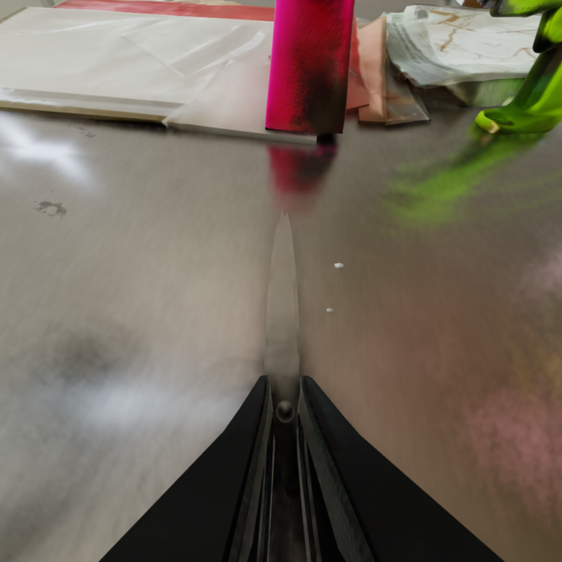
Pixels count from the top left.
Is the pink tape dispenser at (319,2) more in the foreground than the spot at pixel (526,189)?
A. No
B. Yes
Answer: B
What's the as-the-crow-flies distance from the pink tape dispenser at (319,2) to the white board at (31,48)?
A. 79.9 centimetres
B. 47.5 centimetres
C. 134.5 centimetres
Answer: B
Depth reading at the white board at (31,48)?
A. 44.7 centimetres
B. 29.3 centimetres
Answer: B
